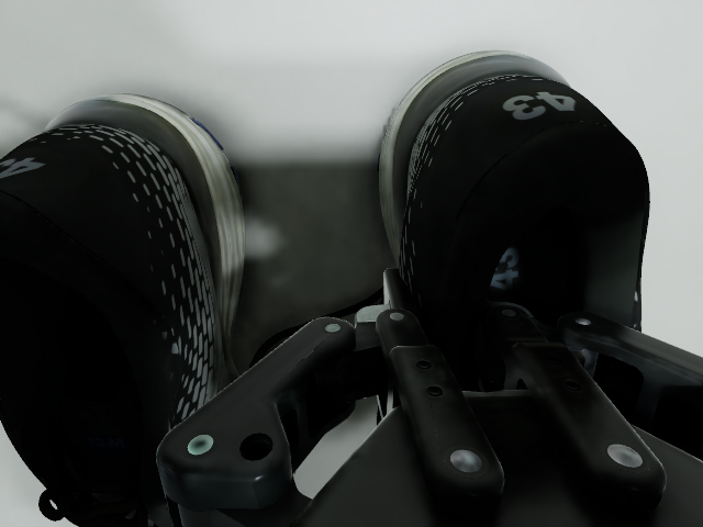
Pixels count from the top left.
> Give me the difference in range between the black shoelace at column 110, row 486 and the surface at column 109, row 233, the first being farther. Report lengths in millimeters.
Along the optical axis, the black shoelace at column 110, row 486 lies beyond the surface at column 109, row 233 by 31mm.
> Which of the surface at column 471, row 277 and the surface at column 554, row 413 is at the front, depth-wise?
Of the two, the surface at column 471, row 277 and the surface at column 554, row 413, the one nearest the camera is the surface at column 554, row 413.
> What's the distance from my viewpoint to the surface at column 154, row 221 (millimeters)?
The camera depth at the surface at column 154, row 221 is 143mm.
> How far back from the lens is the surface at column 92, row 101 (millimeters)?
From the viewpoint of this photo, the surface at column 92, row 101 is 172mm away.
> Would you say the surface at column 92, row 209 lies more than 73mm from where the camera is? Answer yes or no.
Yes.
